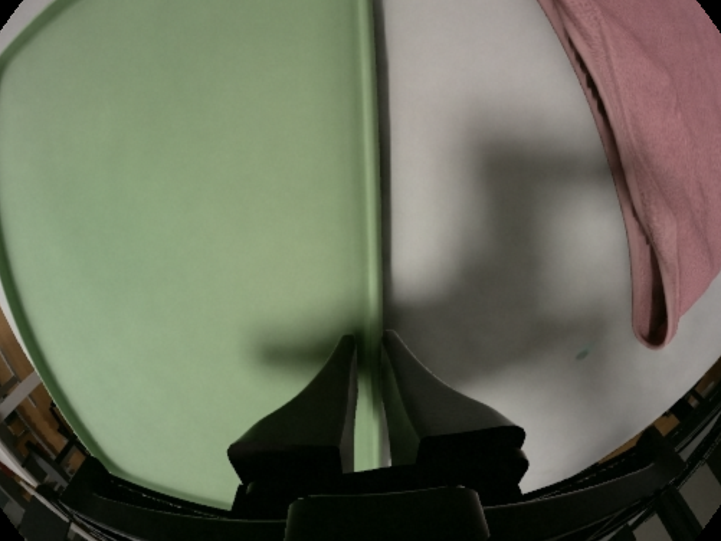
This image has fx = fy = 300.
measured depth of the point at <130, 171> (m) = 0.093
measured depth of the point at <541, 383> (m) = 0.136
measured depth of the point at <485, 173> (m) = 0.100
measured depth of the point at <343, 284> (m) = 0.111
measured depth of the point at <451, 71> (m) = 0.086
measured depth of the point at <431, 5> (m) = 0.077
